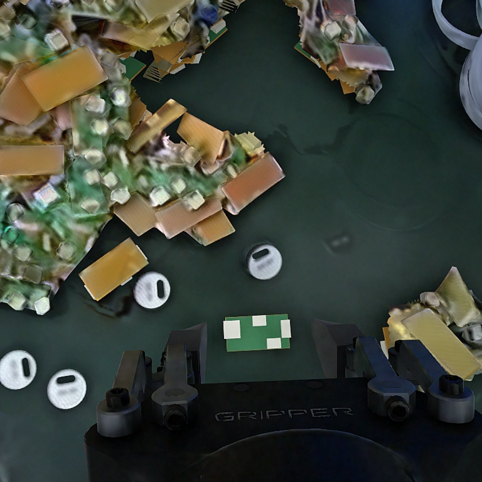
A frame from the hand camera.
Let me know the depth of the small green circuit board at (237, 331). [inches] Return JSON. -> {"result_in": 9.2}
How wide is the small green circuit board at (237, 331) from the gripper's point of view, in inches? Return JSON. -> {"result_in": 0.6}
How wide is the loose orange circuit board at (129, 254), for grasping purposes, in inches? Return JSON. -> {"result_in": 0.6}
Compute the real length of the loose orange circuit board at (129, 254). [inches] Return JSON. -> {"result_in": 1.2}
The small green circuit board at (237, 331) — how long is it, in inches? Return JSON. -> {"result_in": 1.2}
